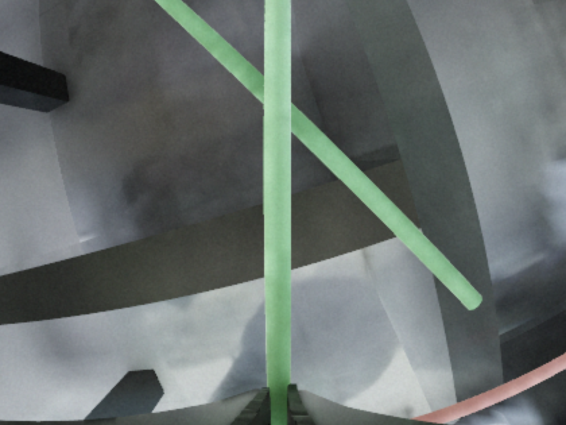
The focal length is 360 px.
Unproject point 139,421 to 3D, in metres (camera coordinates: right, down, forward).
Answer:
(-0.019, 0.028, 0.040)

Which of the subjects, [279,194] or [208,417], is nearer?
[208,417]

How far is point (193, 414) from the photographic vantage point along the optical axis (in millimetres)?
49

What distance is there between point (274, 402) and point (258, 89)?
0.085m

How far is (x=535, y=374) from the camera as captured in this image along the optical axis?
10.4 centimetres

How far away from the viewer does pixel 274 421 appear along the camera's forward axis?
3.38 inches

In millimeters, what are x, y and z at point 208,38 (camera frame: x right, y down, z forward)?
(-23, -51, 96)

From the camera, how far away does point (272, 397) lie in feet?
0.277

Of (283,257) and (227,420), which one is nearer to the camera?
(227,420)

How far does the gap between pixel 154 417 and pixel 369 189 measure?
0.256 feet

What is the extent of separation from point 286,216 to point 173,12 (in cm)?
7.5

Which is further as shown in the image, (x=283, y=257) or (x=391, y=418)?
(x=283, y=257)

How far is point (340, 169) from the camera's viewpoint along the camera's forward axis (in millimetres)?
99

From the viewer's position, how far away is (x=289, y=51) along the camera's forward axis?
72 millimetres

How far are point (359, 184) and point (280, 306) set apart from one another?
0.041 metres

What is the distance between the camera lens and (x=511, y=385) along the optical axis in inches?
4.16

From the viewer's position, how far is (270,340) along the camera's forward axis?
0.082 m
